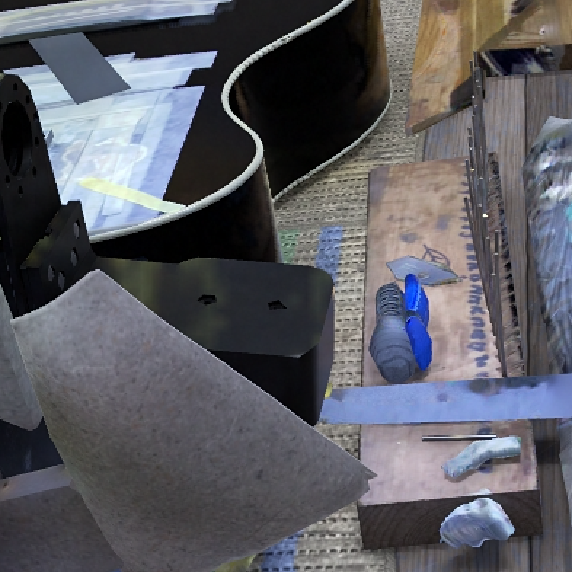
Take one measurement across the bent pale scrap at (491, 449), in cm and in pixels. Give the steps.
Real span: about 3.4 cm
Edge pixels: (441, 468), (520, 439)
Apparent span = sqrt((520 - 441)^2 + (468 - 439)^2) = 84 px
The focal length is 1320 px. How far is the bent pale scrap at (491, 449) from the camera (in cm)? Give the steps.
Distance from the camera = focal length * real span / apparent span = 1320 * 3.4 / 84 = 53.4 cm
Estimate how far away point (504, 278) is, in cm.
63.5
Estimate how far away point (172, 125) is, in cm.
67.4
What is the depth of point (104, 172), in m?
0.639
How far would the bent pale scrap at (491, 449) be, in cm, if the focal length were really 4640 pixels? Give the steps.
Distance from the camera = focal length * real span / apparent span = 4640 * 3.4 / 84 = 187.8 cm
